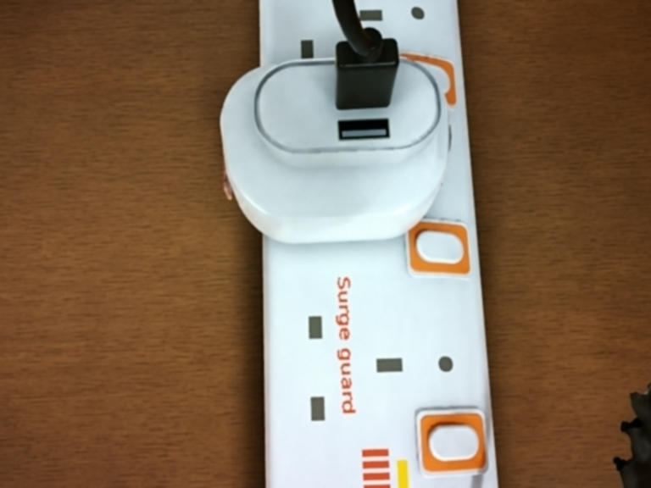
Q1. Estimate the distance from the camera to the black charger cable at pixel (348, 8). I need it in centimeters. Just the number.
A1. 13.5

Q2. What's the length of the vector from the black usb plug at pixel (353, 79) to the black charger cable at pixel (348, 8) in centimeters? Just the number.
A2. 3.0

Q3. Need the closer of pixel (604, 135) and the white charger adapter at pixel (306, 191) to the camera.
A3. white charger adapter at pixel (306, 191)

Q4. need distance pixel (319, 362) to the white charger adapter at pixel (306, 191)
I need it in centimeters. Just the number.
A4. 4.8

